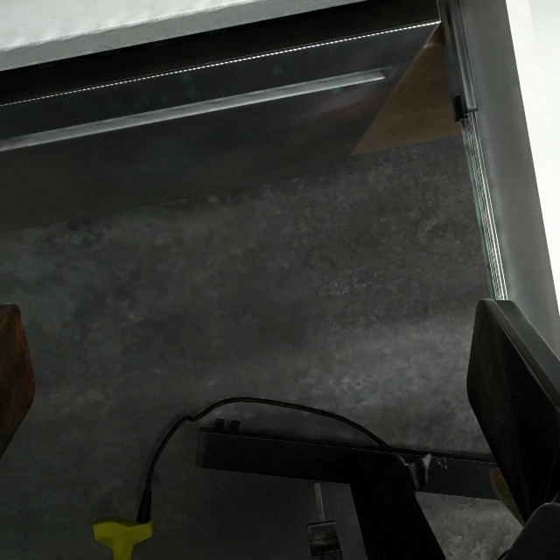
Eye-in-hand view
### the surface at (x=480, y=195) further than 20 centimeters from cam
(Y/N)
Y

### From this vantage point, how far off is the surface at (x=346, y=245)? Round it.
117 centimeters

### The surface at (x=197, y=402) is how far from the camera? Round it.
119 centimeters

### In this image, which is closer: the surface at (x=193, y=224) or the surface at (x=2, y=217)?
The surface at (x=2, y=217)

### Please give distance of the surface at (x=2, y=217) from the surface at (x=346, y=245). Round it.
59 centimeters

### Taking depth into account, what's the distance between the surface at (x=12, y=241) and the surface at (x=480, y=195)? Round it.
97 centimeters

